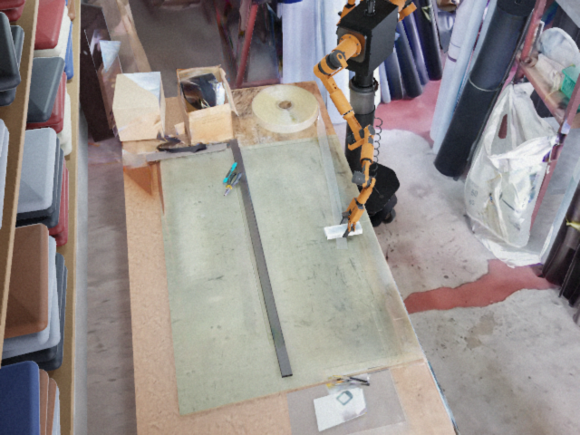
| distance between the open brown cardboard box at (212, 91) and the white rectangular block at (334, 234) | 116 cm |
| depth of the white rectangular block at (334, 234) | 317 cm |
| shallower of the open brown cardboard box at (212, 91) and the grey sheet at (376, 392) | the grey sheet |
